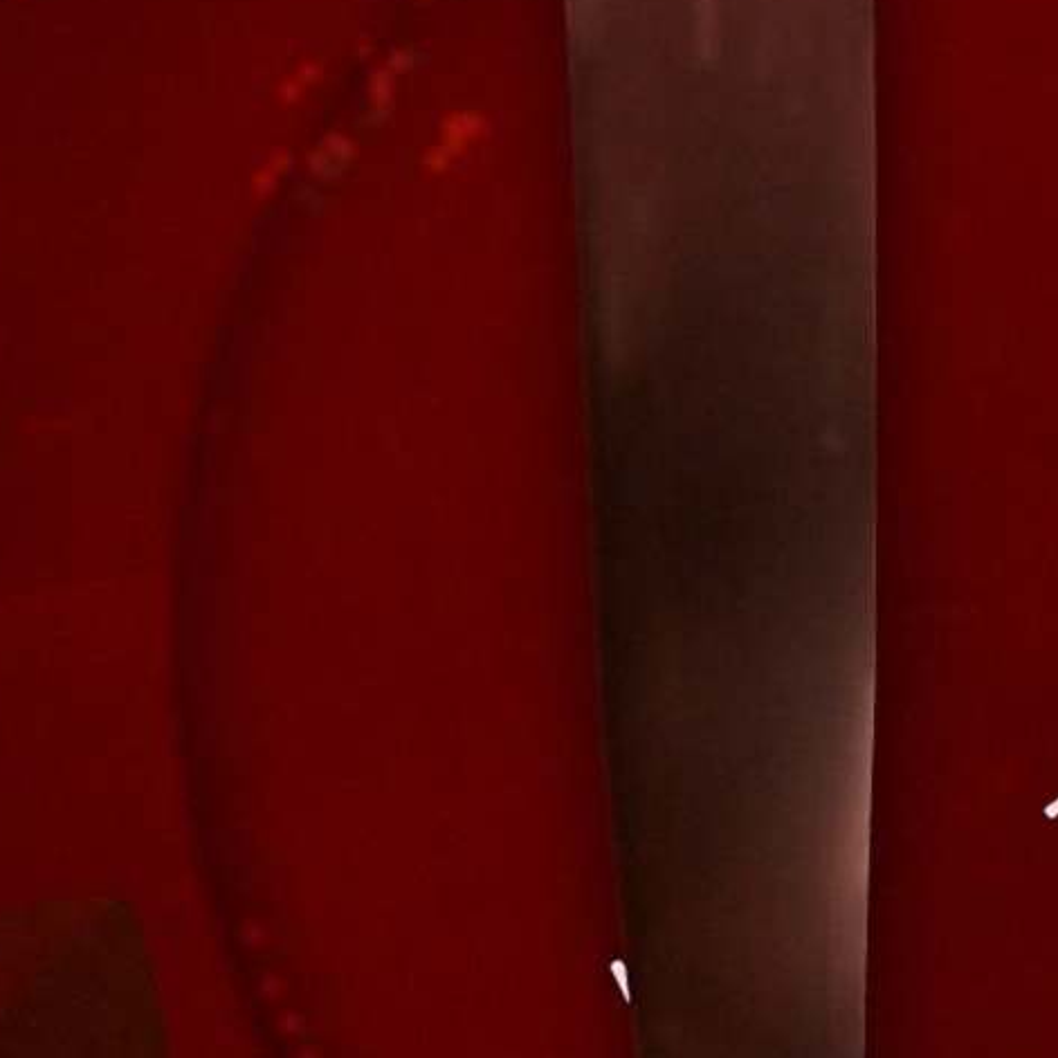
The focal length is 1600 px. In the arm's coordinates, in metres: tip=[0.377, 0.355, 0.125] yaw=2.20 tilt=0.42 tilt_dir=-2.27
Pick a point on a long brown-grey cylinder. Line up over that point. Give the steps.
Long brown-grey cylinder: at (715, 935)
Spot straight below the gripper: (774, 719)
Error right in the image ~ -0.007 m
Error up in the image ~ -0.021 m
Image right, in the arm's axes = (cos(yaw), sin(yaw)) = (cos(2.20), sin(2.20)) = (-0.589, 0.808)
Image up, in the arm's axes = (-sin(yaw), cos(yaw)) = (-0.808, -0.589)
Move = error right * image right + error up * image up = -0.007 * (-0.589, 0.808) + (-0.021) * (-0.808, -0.589) = (0.021, 0.007) m
New position = tip + move = (0.377, 0.355) + (0.021, 0.007) = (0.398, 0.362) m
Distance to move = sqrt(0.021**2 + 0.007**2) = 0.022 m
Already lined up (within 0.02 m)? 0.022 >= 0.02, so no
